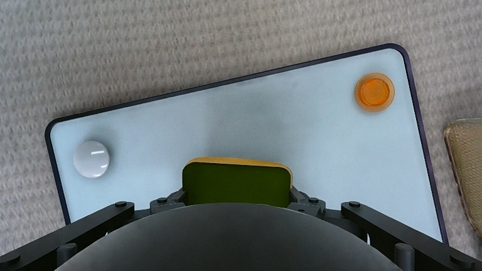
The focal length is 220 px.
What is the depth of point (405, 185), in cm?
17.8
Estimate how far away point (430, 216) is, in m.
0.178
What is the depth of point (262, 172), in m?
0.137
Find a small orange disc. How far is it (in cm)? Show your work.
Location: (372, 89)
Edges: (354, 92), (394, 92)
Size in the image = 394 − 354 = 40 px
True size ≈ 3.0 cm
Distance = focal length × true size / size in the image = 220 × 3.0 / 40 = 16.5 cm
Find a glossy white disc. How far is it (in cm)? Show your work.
Location: (94, 152)
Edges: (73, 159), (110, 159)
Size in the image = 110 − 73 = 37 px
True size ≈ 2.8 cm
Distance = focal length × true size / size in the image = 220 × 2.8 / 37 = 16.6 cm
